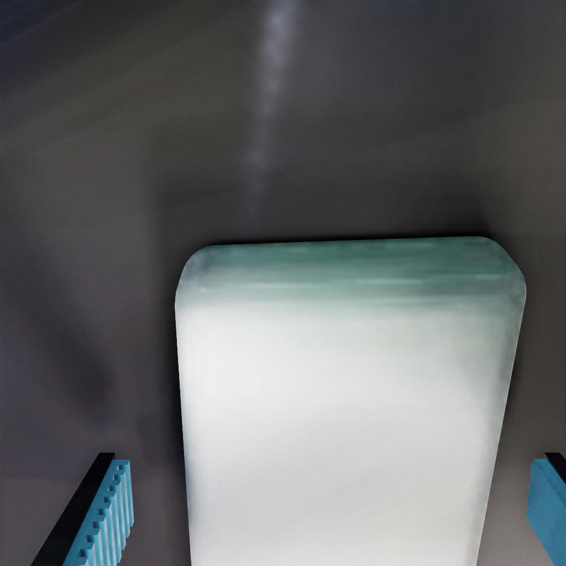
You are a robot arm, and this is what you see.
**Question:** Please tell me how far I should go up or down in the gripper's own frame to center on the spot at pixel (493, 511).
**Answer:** 2.4 centimetres down

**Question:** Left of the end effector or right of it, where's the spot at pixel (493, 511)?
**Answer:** right

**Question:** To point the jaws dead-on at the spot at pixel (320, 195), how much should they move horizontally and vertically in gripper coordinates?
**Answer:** 0.3 centimetres left, 6.6 centimetres up

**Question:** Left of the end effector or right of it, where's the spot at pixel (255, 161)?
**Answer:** left

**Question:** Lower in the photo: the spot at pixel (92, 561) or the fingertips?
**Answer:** the spot at pixel (92, 561)

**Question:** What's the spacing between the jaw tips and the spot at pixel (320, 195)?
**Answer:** 6.7 centimetres

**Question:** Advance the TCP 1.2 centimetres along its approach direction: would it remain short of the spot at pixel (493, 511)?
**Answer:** yes

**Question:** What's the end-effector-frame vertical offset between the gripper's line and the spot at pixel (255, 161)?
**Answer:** 7.4 centimetres up

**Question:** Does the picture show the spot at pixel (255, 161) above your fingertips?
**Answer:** yes

